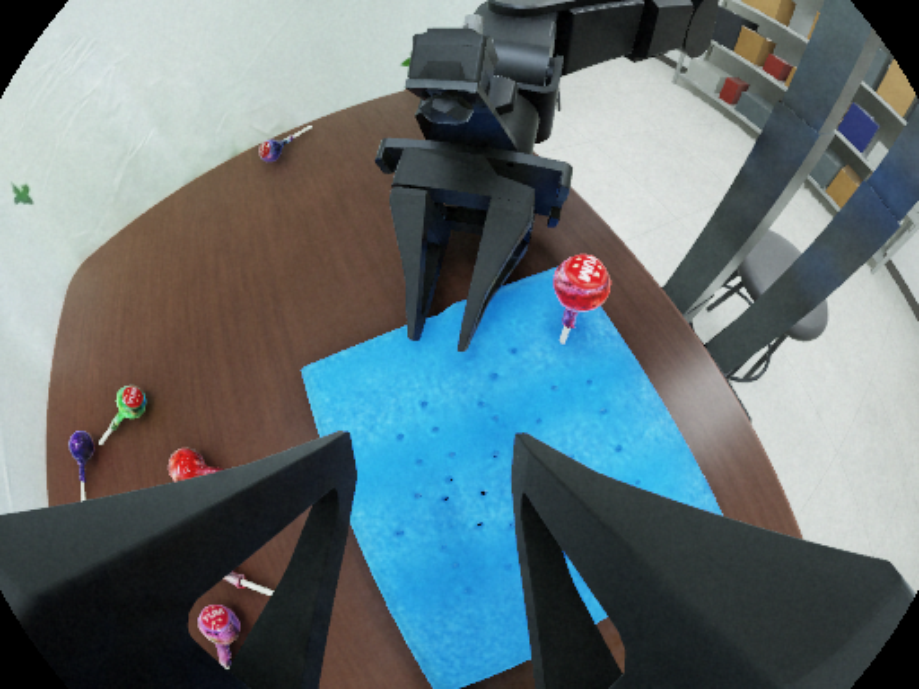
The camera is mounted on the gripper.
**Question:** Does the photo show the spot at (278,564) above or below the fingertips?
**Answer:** below

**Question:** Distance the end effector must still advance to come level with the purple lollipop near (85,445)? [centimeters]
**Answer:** approx. 6.5 centimeters

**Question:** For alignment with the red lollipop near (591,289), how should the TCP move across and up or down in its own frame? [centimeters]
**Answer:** right by 6.1 centimeters, then up by 2.8 centimeters

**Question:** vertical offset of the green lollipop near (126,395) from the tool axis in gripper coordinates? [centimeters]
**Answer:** down by 4.3 centimeters

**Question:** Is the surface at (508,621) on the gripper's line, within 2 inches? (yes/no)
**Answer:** no

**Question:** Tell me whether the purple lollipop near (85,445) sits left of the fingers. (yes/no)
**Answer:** yes

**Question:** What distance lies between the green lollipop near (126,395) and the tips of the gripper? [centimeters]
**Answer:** approx. 26.0 centimeters

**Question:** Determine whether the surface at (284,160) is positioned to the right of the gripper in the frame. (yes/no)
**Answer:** no

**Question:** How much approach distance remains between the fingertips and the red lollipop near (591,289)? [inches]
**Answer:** approx. 2.8 inches

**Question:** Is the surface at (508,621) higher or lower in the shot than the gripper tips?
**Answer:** lower

